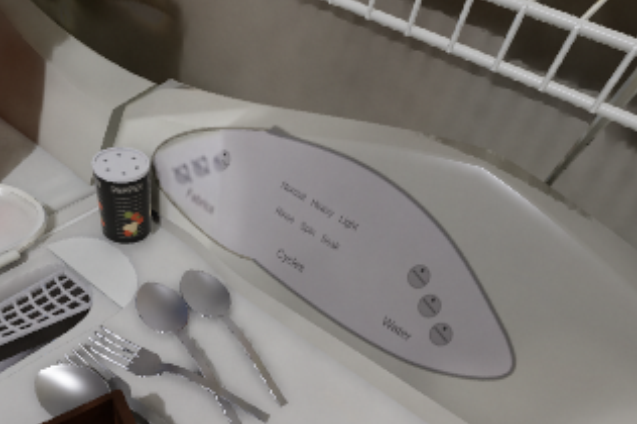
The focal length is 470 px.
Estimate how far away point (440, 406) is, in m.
0.38
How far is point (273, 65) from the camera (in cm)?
77.0
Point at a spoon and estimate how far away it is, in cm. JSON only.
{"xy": [166, 318], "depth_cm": 43.2}
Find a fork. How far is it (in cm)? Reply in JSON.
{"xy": [146, 368], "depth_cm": 39.4}
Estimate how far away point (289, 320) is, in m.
0.44
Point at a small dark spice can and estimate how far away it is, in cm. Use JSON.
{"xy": [132, 202], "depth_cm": 45.1}
